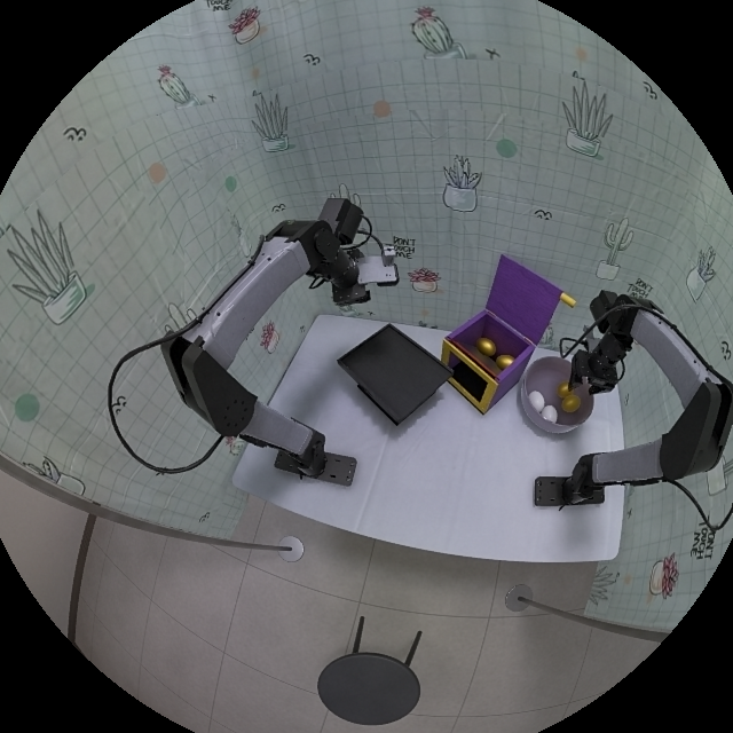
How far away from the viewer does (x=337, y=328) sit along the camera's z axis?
35.76 inches

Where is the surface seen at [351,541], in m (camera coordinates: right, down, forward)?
(-0.073, 0.820, 1.131)

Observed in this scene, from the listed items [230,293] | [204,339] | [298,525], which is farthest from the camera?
[298,525]

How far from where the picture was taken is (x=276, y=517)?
123.6 centimetres

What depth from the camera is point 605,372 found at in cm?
40.1

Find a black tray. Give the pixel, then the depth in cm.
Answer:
(396, 375), 64.1 cm

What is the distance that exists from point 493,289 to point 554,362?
0.274 meters

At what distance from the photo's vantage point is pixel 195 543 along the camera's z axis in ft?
3.779

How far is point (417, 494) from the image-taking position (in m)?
0.566

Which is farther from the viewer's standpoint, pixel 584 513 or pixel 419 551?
pixel 419 551

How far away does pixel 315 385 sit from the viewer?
783 mm

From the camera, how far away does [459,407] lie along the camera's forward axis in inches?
26.67

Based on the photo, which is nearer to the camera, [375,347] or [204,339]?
[204,339]

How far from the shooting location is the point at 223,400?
0.280m

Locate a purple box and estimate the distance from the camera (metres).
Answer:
[528,304], 0.547 metres

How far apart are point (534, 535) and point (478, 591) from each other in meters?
0.782

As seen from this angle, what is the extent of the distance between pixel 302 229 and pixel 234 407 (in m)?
0.238

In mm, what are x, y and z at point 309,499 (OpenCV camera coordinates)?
(-132, 310, 589)

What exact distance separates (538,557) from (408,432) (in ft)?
1.446
